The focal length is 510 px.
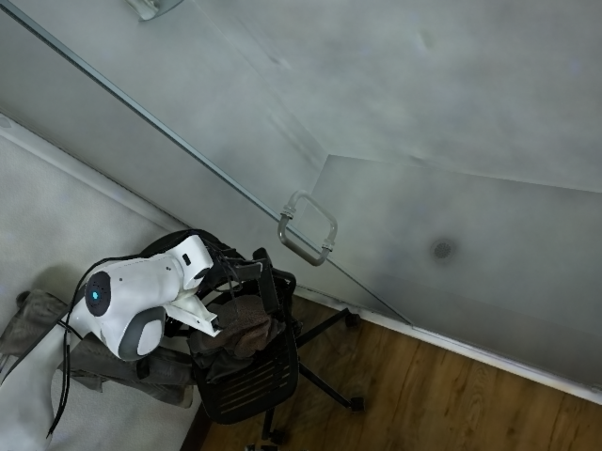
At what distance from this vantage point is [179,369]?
6.168 feet

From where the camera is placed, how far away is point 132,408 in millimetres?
1993

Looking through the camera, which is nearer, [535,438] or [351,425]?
[535,438]

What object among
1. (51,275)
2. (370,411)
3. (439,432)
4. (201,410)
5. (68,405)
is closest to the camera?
(51,275)

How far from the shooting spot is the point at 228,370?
1856 mm

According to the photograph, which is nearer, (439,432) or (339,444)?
(439,432)

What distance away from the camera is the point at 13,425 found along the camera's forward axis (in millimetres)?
757

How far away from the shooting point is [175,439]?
2.215 metres

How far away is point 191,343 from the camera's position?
1887mm

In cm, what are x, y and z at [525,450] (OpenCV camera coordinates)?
(75.7, 76.0, 172.8)

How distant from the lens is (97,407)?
6.117ft

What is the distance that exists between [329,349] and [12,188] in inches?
54.39

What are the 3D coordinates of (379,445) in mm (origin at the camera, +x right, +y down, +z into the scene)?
(302, 848, 1968)

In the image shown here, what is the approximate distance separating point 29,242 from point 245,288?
0.768 meters

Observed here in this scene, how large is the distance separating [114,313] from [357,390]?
150.5 centimetres

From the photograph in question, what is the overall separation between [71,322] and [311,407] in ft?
4.859

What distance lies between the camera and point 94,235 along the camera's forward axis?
171.8 centimetres
